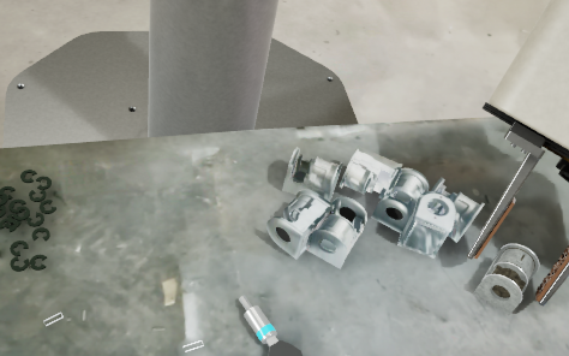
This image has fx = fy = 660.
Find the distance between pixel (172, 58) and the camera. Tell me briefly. Close to 80.0 centimetres.
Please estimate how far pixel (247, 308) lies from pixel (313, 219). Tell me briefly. Around 7.5 centimetres, point to point.
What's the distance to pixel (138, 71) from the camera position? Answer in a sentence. It's about 113.6 centimetres away.
